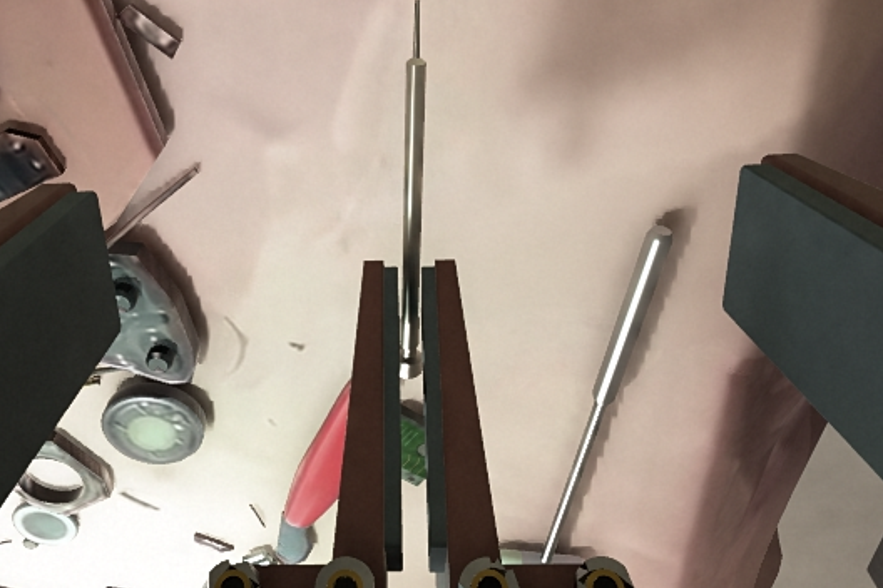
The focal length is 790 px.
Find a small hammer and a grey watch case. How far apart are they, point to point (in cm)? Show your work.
Small hammer: at (631, 318), depth: about 22.6 cm
Grey watch case: at (171, 421), depth: about 25.3 cm
Difference in the image plane: about 14.3 cm
Depth difference = 25.3 - 22.6 = 2.7 cm
Straight-line distance = sqrt(difference in the image plane^2 + depth difference^2) = sqrt(14.3^2 + 2.7^2) = 14.6 cm
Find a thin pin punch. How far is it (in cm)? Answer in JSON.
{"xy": [407, 361], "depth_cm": 18.9}
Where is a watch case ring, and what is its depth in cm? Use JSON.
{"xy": [56, 501], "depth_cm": 27.8}
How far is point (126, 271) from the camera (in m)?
0.220
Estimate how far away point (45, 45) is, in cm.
18.7
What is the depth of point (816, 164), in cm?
9.0
